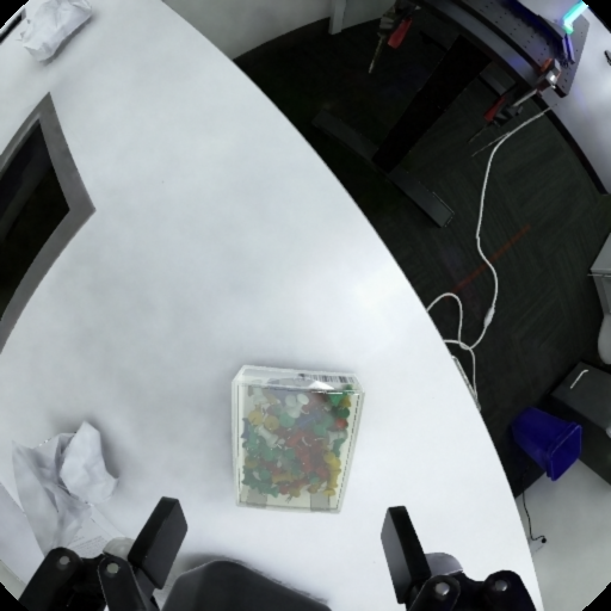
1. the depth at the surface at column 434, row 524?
approximately 182 mm
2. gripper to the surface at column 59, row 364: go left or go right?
left
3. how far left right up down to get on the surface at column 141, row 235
left 90 mm / up 123 mm
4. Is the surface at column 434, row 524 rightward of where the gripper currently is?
yep
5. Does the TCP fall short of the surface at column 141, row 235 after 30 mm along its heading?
yep
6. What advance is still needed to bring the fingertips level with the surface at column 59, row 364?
approximately 61 mm
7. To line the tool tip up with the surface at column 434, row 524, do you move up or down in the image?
down
